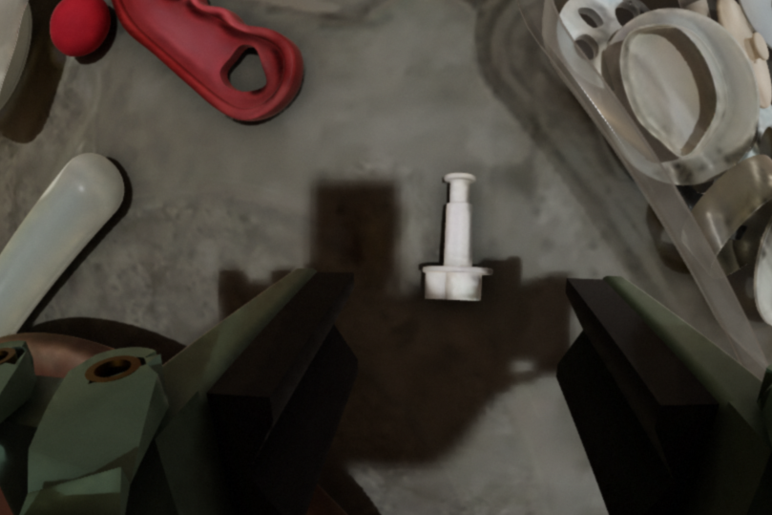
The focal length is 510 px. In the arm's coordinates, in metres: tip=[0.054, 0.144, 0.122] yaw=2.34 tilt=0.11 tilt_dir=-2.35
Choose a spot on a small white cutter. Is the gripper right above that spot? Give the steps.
Small white cutter: at (458, 253)
Spot straight below the gripper: (457, 282)
Gap right in the image ≈ 0.001 m
Gap up in the image ≈ 0.008 m
Image right, in the arm's axes = (cos(yaw), sin(yaw)) = (cos(2.34), sin(2.34)) = (-0.696, 0.718)
Image up, in the arm's axes = (-sin(yaw), cos(yaw)) = (-0.718, -0.696)
Move = gap right * image right + gap up * image up = 0.001 * (-0.696, 0.718) + 0.008 * (-0.718, -0.696) = (-0.006, -0.005) m
New position = tip + move = (0.054, 0.144) + (-0.006, -0.005) = (0.048, 0.139) m
Distance to move = sqrt((-0.006)^2 + (-0.005)^2) = 0.008 m
Lined up (within 0.02 m)? 0.008 < 0.02, so yes
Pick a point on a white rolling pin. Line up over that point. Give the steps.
White rolling pin: at (53, 222)
Spot straight below the gripper: (457, 282)
Gap right in the image ≈ -0.140 m
Gap up in the image ≈ 0.022 m
Image right, in the arm's axes = (cos(yaw), sin(yaw)) = (cos(2.34), sin(2.34)) = (-0.696, 0.718)
Image up, in the arm's axes = (-sin(yaw), cos(yaw)) = (-0.718, -0.696)
Move = gap right * image right + gap up * image up = -0.140 * (-0.696, 0.718) + 0.022 * (-0.718, -0.696) = (0.082, -0.116) m
New position = tip + move = (0.054, 0.144) + (0.082, -0.116) = (0.136, 0.028) m
Distance to move = sqrt(0.082^2 + (-0.116)^2) = 0.142 m
Already lined up (within 0.02 m)? 0.142 >= 0.02, so no
